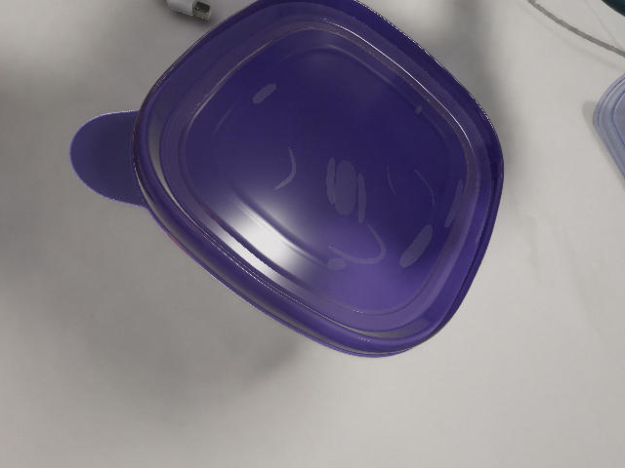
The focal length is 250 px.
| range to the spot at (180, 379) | 8.4 centimetres. |
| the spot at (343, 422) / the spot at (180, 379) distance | 6.4 centimetres. |
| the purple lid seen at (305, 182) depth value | 11.5 centimetres. |
